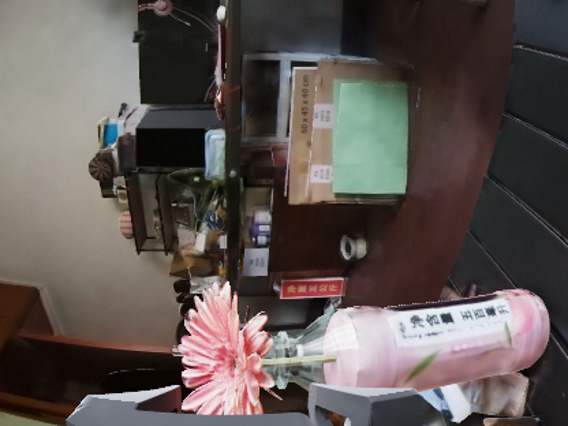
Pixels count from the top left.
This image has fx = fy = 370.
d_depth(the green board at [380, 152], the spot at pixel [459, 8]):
40 cm
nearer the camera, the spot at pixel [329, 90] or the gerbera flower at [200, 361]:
the gerbera flower at [200, 361]
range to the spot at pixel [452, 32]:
100 cm
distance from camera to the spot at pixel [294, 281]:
207 cm
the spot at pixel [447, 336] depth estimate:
20 cm
